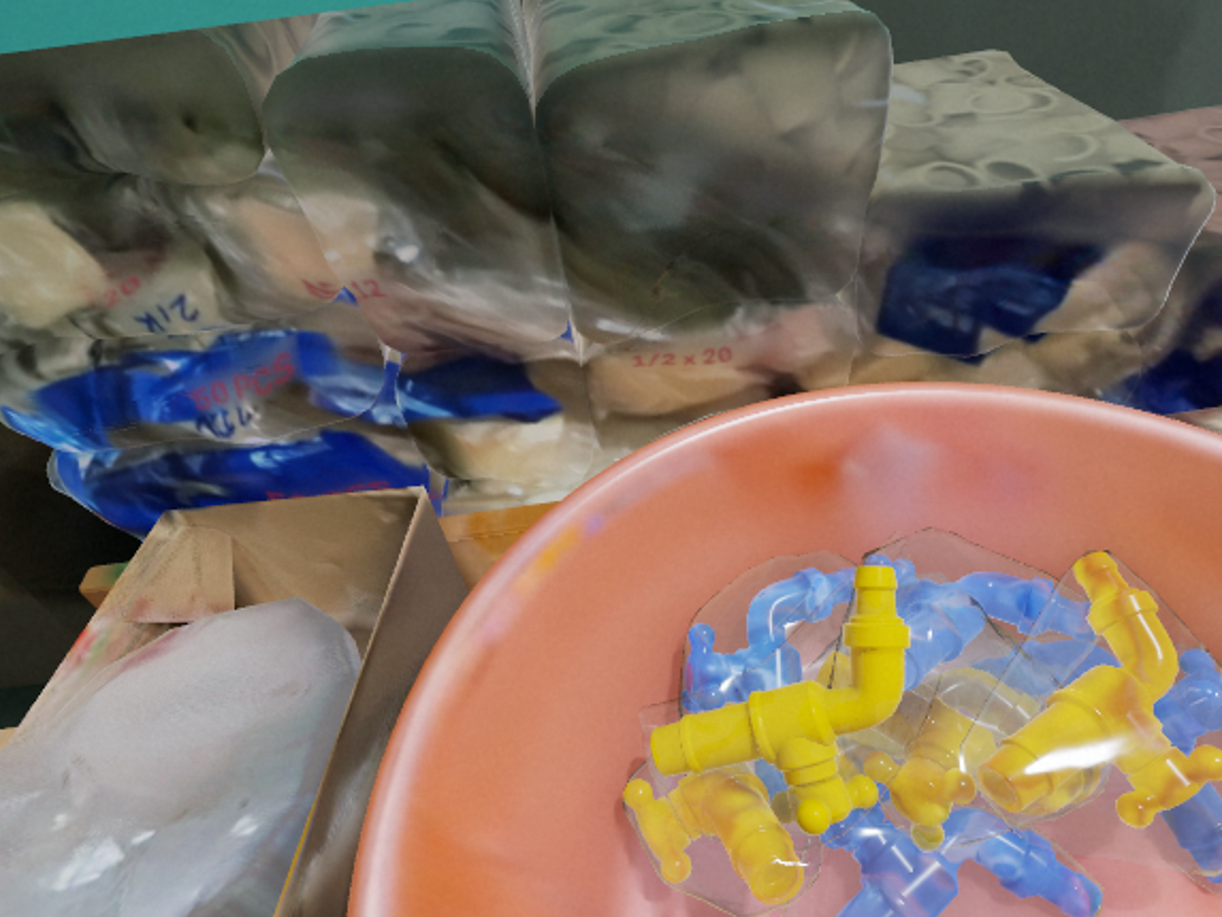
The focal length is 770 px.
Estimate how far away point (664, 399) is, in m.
0.42
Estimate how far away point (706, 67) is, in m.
0.27
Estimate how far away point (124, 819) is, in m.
0.24
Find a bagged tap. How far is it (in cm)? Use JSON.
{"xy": [1105, 764], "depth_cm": 25.8}
